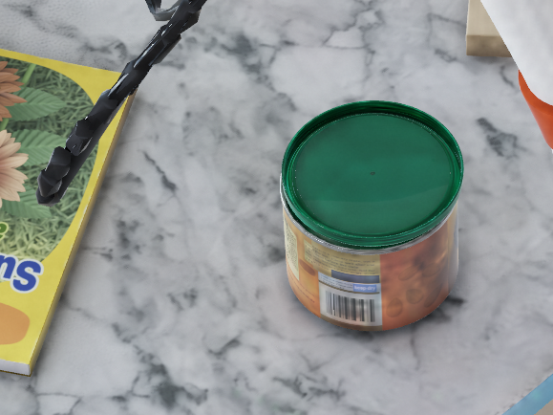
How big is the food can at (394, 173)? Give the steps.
Physical size ≈ 8.7 cm
Endpoints: (280, 173), (463, 173)
Size in pixels = 463 - 280 = 183 px
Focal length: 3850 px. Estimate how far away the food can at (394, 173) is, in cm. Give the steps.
Distance = focal length · physical size / size in pixels = 3850 · 8.7 / 183 = 183.0 cm
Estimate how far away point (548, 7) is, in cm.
129.6
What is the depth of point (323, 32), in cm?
197.1
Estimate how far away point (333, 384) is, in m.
1.83
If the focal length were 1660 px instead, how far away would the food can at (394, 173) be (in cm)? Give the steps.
Distance = focal length · physical size / size in pixels = 1660 · 8.7 / 183 = 78.9 cm
